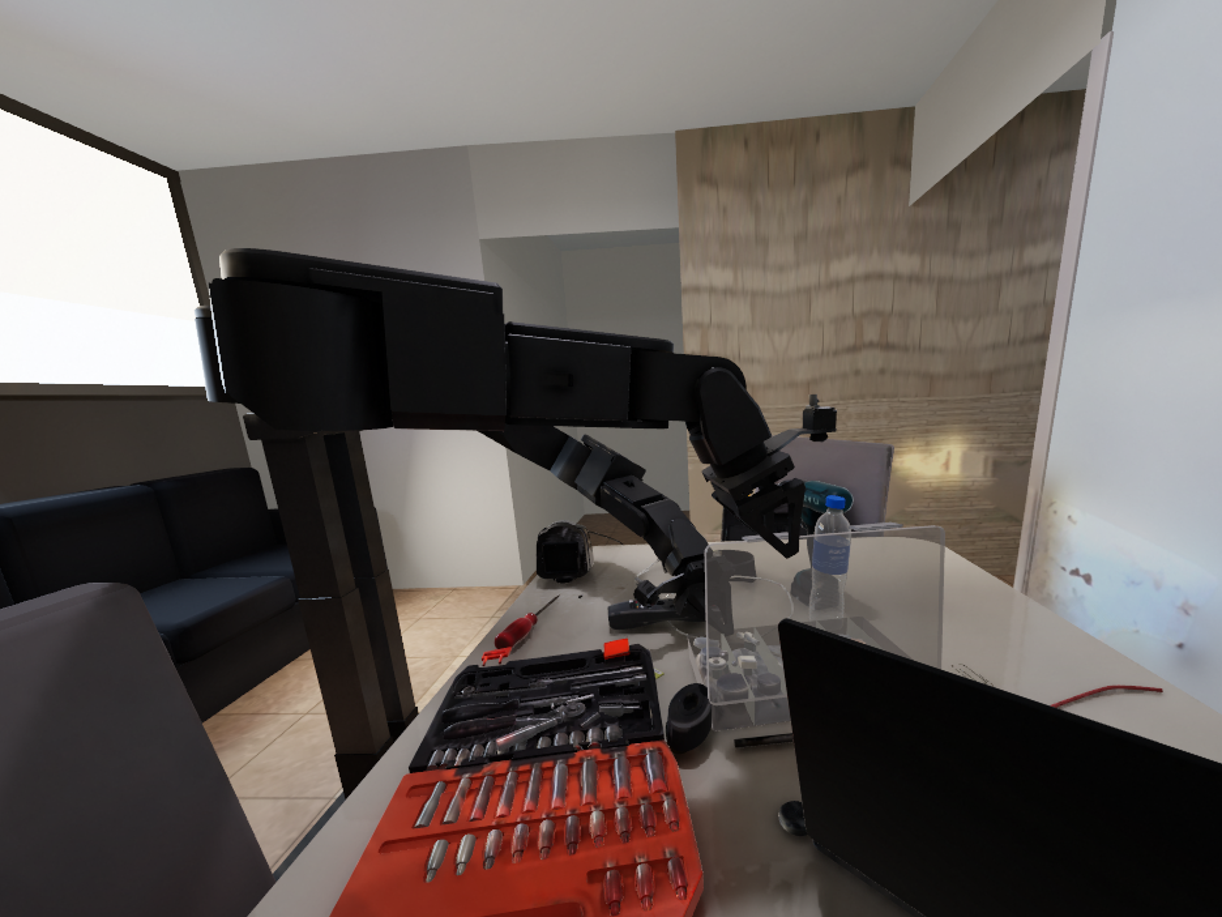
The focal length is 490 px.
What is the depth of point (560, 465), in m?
1.003
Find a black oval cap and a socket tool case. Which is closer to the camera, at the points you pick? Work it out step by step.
Black oval cap: at (682, 736), depth ≈ 50.8 cm
Socket tool case: at (573, 814), depth ≈ 42.6 cm
Compare the depths: 42.6 < 50.8
Closer: socket tool case
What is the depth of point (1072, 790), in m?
0.228
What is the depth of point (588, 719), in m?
0.543
